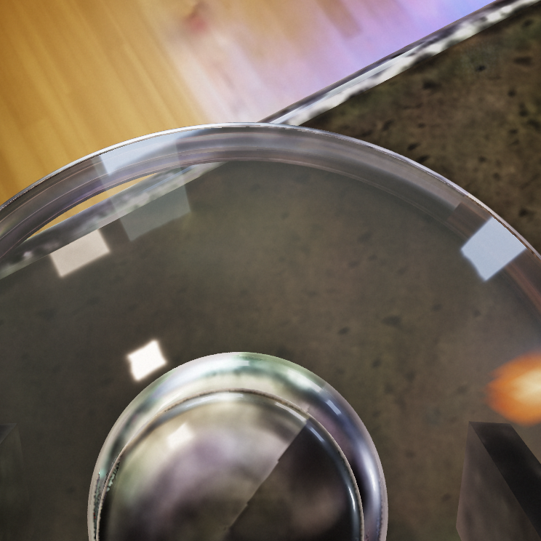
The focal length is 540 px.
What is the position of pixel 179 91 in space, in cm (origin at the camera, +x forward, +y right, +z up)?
(120.7, -20.3, 39.7)

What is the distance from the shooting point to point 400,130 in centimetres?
16.2

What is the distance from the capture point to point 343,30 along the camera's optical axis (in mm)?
1252

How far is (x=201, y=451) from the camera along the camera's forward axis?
86 mm

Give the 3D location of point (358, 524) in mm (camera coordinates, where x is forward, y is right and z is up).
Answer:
(85, 14, -40)

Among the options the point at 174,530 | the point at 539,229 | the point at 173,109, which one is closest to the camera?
the point at 174,530

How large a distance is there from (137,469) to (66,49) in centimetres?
134.3

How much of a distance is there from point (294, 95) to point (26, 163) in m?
0.597

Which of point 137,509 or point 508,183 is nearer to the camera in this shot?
point 137,509

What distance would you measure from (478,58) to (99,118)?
1.142m

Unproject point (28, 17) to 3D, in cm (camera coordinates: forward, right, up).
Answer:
(125.7, -56.0, 58.5)

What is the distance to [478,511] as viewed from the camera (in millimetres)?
81

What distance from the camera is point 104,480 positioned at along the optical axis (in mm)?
109

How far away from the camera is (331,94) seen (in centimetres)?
16.6

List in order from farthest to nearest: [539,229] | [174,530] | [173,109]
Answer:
1. [173,109]
2. [539,229]
3. [174,530]

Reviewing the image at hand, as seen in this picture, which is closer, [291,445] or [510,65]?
[291,445]

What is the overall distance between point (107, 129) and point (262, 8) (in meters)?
0.462

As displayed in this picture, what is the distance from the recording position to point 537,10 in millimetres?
174

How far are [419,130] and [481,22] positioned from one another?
45 mm

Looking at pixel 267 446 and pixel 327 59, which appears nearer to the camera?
pixel 267 446

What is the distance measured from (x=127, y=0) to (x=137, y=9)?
0.112ft

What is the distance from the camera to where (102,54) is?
123.2cm

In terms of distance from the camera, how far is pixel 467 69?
16.8 centimetres
